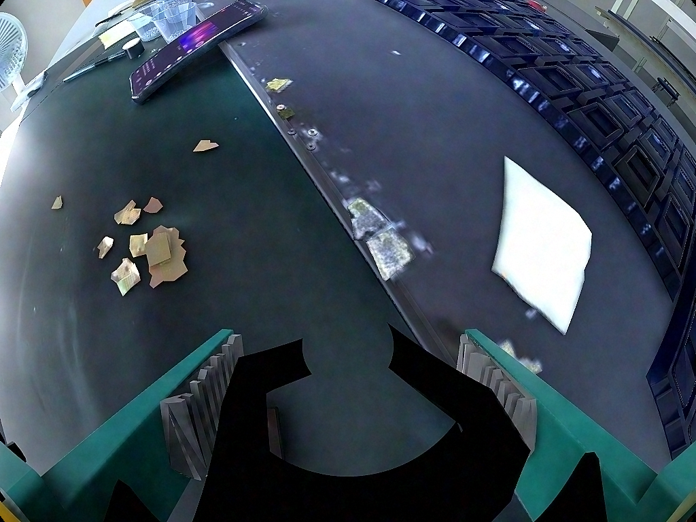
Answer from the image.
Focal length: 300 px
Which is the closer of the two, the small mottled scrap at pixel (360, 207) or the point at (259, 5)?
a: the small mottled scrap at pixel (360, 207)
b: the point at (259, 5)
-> a: the small mottled scrap at pixel (360, 207)
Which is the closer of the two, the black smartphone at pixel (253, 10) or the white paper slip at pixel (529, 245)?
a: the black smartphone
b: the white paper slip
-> b: the white paper slip
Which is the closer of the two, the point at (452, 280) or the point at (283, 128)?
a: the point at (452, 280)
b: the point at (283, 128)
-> a: the point at (452, 280)
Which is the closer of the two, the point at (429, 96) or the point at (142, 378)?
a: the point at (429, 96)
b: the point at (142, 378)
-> b: the point at (142, 378)
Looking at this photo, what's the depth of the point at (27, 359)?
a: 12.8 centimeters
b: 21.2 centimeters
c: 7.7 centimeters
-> a: 12.8 centimeters
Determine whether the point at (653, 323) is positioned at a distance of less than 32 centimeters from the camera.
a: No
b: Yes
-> b: Yes
